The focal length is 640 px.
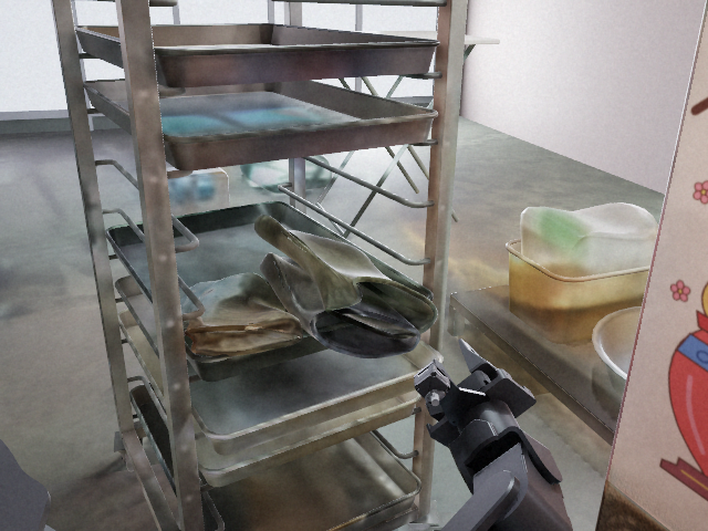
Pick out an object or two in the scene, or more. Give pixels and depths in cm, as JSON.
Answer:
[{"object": "baking tray", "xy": [195, 65], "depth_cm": 72.1}, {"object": "metal tray trolley", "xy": [124, 439], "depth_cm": 138.2}, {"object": "grey mitt", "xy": [342, 276], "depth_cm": 82.3}]

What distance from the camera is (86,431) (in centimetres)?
161.4

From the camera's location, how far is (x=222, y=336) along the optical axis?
87.4cm

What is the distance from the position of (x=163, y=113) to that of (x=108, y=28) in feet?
0.75

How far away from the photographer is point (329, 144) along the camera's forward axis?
840 millimetres

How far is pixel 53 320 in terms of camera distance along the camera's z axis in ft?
7.10

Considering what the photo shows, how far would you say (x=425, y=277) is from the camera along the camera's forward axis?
41.07 inches

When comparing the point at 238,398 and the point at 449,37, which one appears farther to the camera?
the point at 238,398

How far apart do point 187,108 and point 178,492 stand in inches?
25.73

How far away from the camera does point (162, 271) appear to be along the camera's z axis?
78.3cm

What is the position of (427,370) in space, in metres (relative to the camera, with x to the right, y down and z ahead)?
(0.070, 0.100, 0.610)

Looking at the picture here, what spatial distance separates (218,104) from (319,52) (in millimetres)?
466

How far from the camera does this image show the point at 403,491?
3.949 feet

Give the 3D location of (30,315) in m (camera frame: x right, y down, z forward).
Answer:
(-1.108, 0.172, 2.193)

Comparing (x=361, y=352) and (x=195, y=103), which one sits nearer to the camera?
(x=361, y=352)

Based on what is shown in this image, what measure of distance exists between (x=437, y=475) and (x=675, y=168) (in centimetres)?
94.7

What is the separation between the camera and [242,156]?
0.79m

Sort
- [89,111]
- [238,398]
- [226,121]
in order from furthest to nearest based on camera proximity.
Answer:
1. [89,111]
2. [226,121]
3. [238,398]
